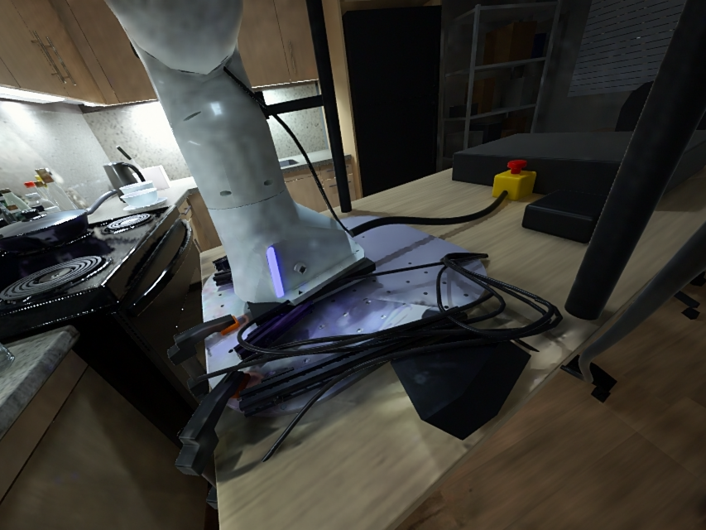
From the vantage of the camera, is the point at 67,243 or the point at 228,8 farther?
the point at 67,243

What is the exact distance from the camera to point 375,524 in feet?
0.609

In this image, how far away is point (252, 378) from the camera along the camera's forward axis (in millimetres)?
300

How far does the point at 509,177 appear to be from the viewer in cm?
63.0

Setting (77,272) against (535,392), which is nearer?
(535,392)

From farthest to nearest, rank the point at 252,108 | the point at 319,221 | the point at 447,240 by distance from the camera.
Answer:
the point at 447,240, the point at 319,221, the point at 252,108

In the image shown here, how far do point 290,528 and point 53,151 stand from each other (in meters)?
2.363

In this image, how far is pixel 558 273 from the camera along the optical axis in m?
0.388

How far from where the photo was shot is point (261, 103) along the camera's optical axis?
1.038 ft

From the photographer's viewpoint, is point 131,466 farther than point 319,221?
Yes

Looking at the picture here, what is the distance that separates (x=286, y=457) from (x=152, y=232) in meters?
0.914

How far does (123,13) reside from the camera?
0.181m

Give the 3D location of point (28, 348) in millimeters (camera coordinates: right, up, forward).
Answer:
(-646, -165, 489)

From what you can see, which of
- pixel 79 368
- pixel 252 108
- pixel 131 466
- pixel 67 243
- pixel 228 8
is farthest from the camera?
pixel 67 243

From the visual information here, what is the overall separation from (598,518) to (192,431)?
4.065ft

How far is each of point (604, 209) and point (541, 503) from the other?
3.520ft

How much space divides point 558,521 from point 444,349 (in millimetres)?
1051

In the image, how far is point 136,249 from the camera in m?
0.708

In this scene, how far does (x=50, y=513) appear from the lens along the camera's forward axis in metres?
0.424

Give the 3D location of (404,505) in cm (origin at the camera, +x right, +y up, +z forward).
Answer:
(3.9, -18.5, 19.2)

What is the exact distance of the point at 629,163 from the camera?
0.751 ft

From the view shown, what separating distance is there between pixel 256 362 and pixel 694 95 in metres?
0.436

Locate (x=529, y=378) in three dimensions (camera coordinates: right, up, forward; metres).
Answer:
(0.182, -0.118, 0.259)
